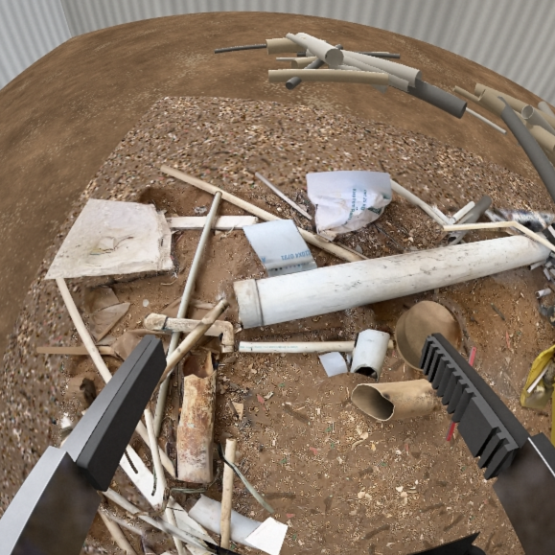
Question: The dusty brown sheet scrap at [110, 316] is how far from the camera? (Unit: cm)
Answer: ~73.1 centimetres

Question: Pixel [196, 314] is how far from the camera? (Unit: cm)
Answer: ~74.2 centimetres

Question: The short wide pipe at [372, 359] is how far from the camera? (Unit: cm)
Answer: ~62.1 centimetres

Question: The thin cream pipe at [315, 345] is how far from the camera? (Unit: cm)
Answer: ~70.1 centimetres

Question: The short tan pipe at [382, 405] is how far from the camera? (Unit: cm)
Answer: ~65.4 centimetres

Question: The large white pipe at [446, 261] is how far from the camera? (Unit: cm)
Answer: ~72.4 centimetres

